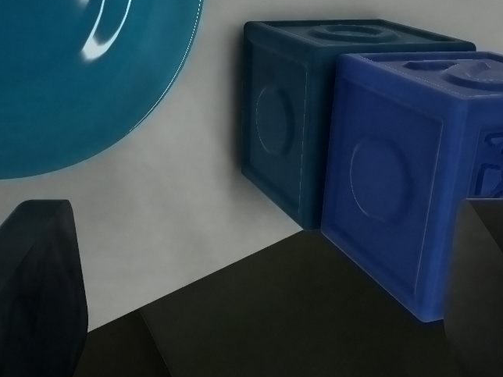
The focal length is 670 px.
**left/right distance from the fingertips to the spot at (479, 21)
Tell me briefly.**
Looks like 8.1 cm right.

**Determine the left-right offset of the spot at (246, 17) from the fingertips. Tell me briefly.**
From here, 0.8 cm left.

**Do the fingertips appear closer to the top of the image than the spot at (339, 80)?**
No.

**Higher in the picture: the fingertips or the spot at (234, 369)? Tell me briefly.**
In the picture, the fingertips appear higher than the spot at (234, 369).

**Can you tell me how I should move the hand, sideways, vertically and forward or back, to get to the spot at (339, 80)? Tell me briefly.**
1.9 cm right, 0.0 cm up and 9.9 cm forward to get there.

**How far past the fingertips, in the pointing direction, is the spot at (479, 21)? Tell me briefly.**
Something like 18.7 cm.

